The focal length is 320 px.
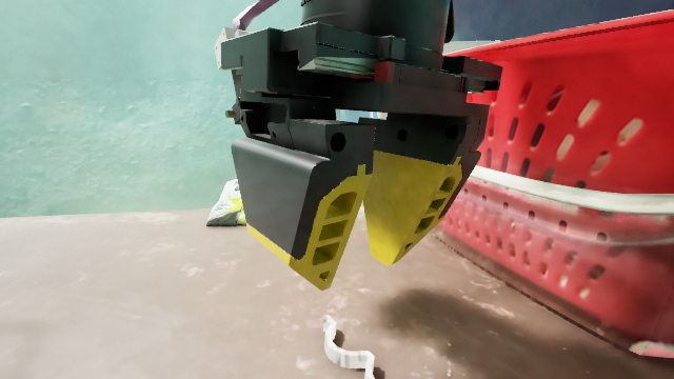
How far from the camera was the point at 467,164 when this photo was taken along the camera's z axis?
0.144m

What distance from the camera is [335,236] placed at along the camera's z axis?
117 mm

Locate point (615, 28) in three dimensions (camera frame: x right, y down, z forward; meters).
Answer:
(0.136, -0.079, 0.156)

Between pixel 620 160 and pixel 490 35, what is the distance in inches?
27.34

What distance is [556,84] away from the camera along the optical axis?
19.1cm

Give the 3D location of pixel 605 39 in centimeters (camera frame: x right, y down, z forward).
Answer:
(13.7, -7.7, 16.3)

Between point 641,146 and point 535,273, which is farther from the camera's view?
point 535,273

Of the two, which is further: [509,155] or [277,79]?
[509,155]

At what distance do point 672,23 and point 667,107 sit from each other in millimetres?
37

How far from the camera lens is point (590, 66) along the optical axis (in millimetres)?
173

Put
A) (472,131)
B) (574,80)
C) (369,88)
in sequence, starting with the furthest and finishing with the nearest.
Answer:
(574,80) > (472,131) > (369,88)

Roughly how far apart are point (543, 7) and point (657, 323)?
2.102 ft

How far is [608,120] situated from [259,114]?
18.3 centimetres

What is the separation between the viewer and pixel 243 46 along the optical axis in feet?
0.349

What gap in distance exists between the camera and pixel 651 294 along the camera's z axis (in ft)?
0.549

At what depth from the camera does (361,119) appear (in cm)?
17.2

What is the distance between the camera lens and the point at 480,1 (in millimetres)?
759

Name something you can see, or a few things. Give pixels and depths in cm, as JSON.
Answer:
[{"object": "green packet", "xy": [231, 203], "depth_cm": 36.7}]
